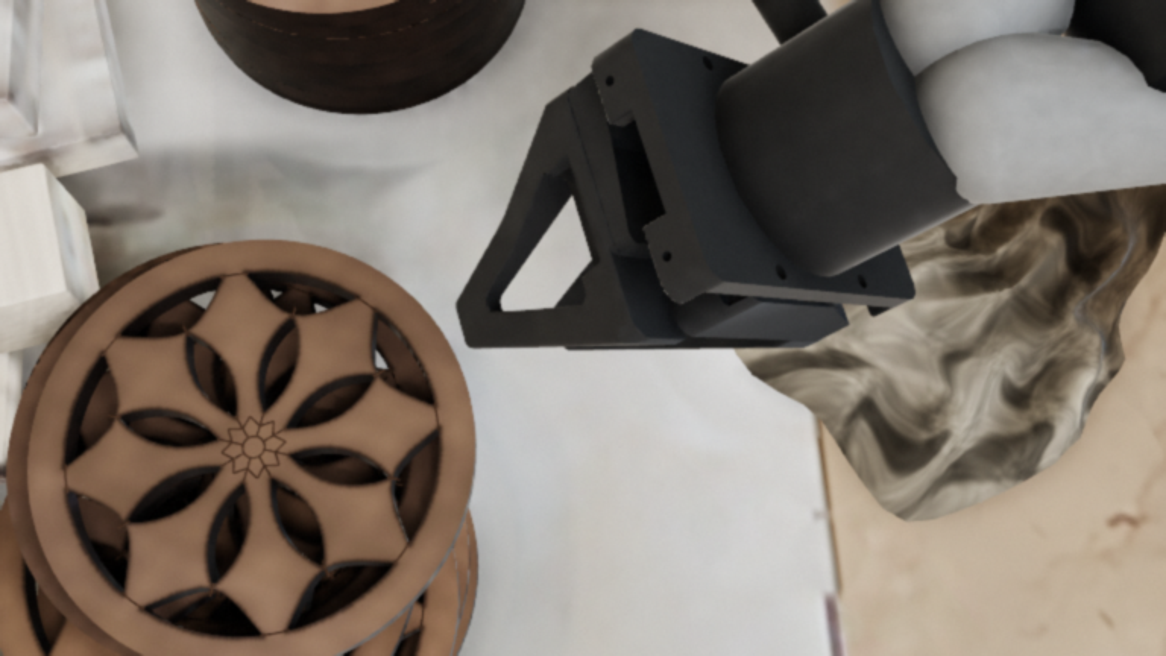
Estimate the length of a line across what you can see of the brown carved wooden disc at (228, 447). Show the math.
True size ≈ 13.6 cm
Opposite edges: (29, 447), (476, 447)
Size in pixels = 476 − 29 = 447 px
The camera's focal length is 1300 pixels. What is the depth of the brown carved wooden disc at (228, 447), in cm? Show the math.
Depth = focal length × true size / size in pixels = 1300 × 13.6 / 447 = 39.6 cm
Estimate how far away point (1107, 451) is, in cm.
48.7
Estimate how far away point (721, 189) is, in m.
0.30
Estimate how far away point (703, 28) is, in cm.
53.1
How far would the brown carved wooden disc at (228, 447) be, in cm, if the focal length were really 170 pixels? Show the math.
Depth = focal length × true size / size in pixels = 170 × 13.6 / 447 = 5.2 cm
